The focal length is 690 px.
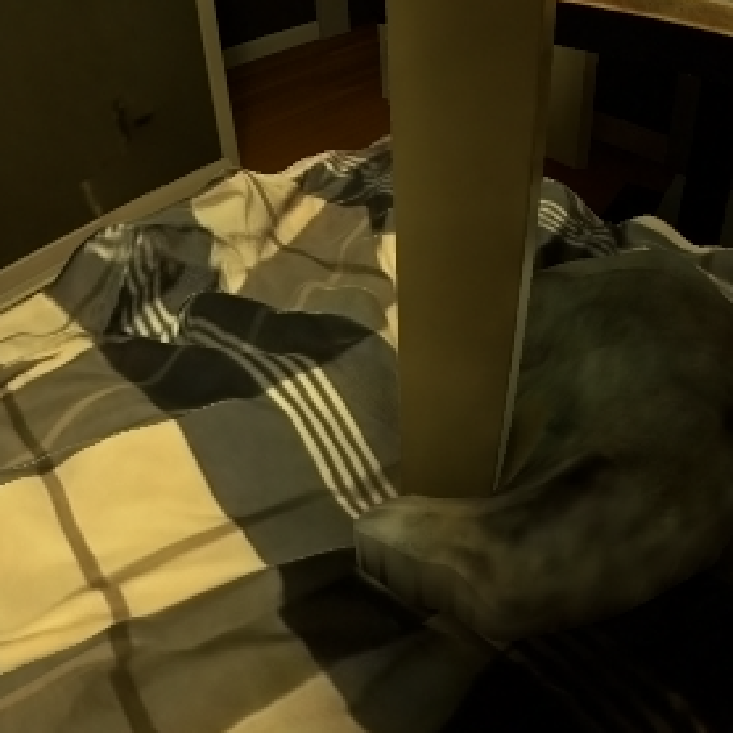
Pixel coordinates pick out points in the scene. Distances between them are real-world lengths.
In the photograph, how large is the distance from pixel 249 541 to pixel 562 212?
1.206 ft

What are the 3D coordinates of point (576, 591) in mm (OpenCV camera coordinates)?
(86, 93, 266)

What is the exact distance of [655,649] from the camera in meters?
0.27

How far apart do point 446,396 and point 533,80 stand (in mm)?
154

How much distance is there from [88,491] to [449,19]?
293 millimetres

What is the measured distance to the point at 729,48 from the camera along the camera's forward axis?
0.48 metres

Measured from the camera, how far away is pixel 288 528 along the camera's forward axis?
1.206ft

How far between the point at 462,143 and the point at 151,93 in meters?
1.76

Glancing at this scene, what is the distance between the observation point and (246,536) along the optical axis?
0.36m

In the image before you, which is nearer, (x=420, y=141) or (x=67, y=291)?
(x=420, y=141)

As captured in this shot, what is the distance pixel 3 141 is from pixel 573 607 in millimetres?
1700

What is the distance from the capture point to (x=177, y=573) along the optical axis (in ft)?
1.10

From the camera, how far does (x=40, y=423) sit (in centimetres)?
43.0

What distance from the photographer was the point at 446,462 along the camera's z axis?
0.34 meters

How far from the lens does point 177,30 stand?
5.529 ft

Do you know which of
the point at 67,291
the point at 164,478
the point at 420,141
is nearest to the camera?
the point at 420,141

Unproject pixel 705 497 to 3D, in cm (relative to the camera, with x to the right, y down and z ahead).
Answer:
(14.0, 5.5, 25.9)

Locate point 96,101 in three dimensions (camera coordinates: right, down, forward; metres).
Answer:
(-0.712, -0.689, 1.623)

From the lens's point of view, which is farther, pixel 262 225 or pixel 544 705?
pixel 262 225

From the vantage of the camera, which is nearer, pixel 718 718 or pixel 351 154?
pixel 718 718

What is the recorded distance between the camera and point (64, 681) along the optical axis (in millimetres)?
248

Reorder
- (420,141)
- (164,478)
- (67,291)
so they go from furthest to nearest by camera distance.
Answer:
(67,291), (164,478), (420,141)

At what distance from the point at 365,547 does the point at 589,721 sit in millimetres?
129
